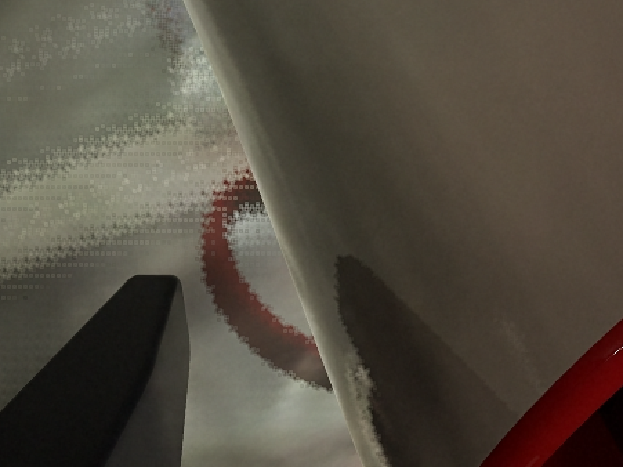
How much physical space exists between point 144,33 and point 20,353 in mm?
88

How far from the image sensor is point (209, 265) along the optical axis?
0.801 feet

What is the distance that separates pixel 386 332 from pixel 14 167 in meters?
0.137

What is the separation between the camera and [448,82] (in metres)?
0.071

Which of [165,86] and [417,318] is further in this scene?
[165,86]

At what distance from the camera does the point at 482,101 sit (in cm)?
6.8

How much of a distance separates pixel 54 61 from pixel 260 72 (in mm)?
98

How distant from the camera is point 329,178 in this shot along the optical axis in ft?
0.271

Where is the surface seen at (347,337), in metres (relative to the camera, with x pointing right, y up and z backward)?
(0.003, -0.008, -0.083)

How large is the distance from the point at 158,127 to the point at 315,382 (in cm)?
11.7

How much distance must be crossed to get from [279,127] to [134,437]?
2.7 centimetres

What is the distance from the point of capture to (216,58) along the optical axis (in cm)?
10.9

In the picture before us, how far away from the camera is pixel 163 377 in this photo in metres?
0.087

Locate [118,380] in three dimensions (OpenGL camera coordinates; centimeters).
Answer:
(-1.3, -1.0, -8.0)

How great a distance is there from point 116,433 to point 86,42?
0.390ft

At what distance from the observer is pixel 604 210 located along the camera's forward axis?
6.0cm

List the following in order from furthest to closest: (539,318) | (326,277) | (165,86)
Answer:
(165,86) → (326,277) → (539,318)

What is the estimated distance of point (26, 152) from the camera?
0.649 feet

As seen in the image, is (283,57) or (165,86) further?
(165,86)

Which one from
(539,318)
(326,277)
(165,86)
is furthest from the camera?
(165,86)

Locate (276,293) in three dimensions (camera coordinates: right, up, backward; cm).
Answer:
(-0.8, -1.4, -26.2)

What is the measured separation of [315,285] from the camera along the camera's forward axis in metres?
0.088

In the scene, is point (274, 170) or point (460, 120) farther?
point (274, 170)
